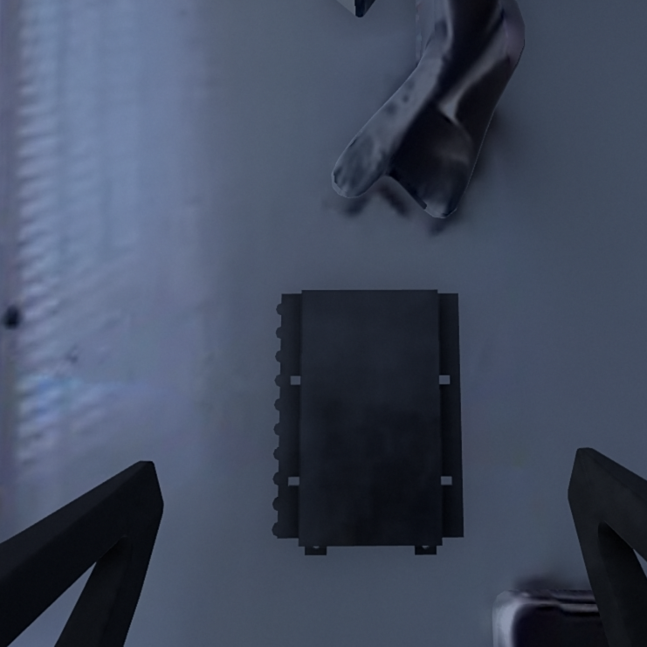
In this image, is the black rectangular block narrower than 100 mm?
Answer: Yes
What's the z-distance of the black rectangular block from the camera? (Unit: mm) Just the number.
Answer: 183
